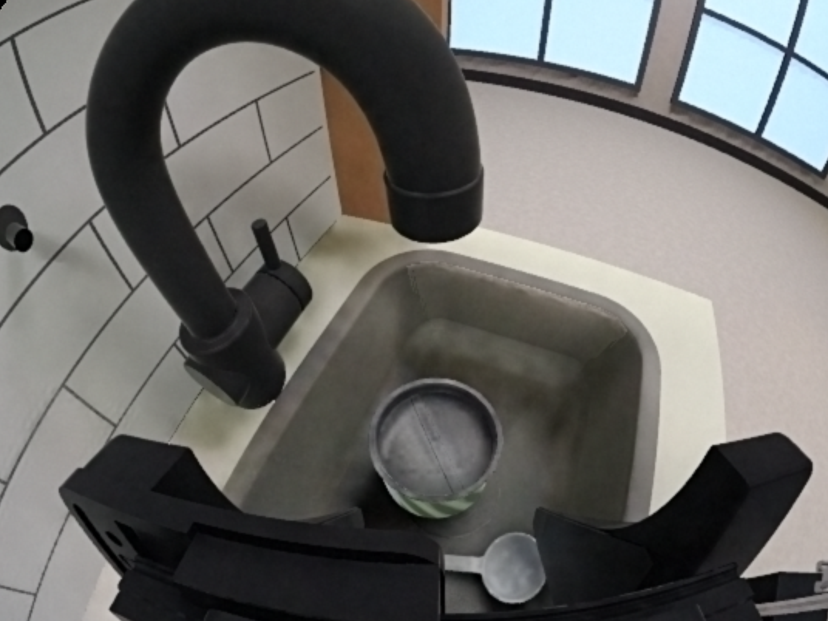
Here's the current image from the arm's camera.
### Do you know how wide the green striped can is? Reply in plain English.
Just about 2.5 inches.

